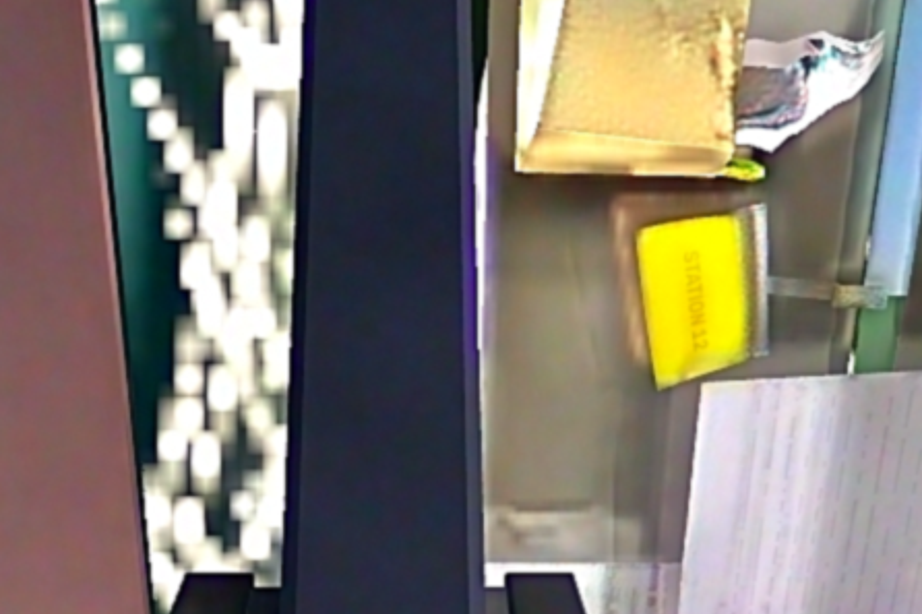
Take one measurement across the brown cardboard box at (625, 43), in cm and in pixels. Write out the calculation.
Real span: about 10.7 cm
Edges: (519, 40), (743, 48)
Span in pixels = sqrt((743 - 519)^2 + (48 - 40)^2) = 224 px
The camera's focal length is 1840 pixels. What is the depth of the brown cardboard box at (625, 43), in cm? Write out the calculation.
Depth = focal length * real span / span in pixels = 1840 * 10.7 / 224 = 87.9 cm
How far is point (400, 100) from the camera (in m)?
0.187
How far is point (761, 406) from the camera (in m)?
0.961
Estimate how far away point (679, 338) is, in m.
0.945
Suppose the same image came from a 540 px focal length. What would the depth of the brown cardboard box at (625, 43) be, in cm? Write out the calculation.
Depth = focal length * real span / span in pixels = 540 * 10.7 / 224 = 25.8 cm
